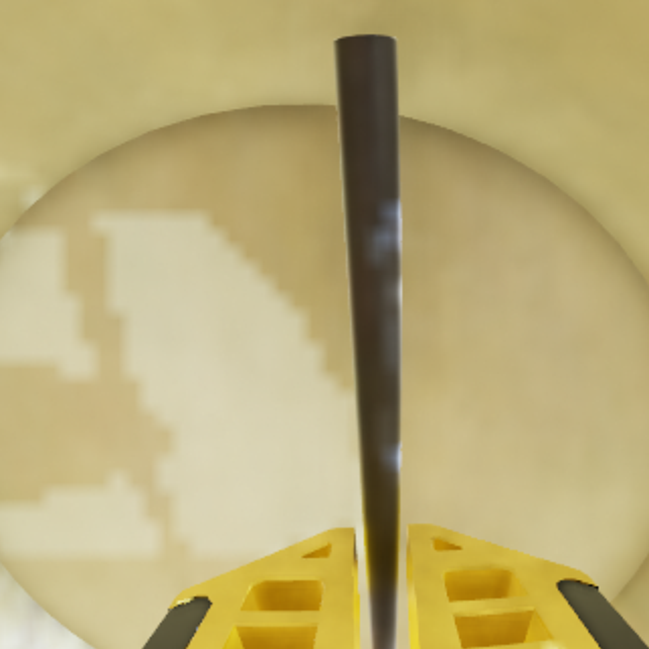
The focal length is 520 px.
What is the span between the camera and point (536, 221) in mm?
110

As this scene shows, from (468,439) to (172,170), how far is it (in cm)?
10.0

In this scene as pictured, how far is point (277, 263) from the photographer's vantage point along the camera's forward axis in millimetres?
117

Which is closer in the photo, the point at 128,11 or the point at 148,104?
the point at 128,11

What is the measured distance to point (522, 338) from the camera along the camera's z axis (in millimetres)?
121

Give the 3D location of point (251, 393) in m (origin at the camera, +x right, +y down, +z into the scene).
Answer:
(-0.018, 0.017, 0.130)

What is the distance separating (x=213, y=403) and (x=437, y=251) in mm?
67

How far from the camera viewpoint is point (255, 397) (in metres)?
0.131

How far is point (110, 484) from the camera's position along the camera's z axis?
0.474 feet

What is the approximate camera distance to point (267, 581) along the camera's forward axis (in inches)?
2.70

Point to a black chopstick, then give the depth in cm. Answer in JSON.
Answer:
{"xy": [368, 277], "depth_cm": 6.4}

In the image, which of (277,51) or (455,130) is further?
(455,130)

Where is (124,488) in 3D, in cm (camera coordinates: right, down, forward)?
(-6.2, 4.7, 14.5)

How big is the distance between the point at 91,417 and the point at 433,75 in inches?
4.69

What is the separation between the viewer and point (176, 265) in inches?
4.62

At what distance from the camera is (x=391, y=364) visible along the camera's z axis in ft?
0.228

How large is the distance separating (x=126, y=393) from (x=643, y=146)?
0.129 meters

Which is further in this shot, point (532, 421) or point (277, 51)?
point (532, 421)
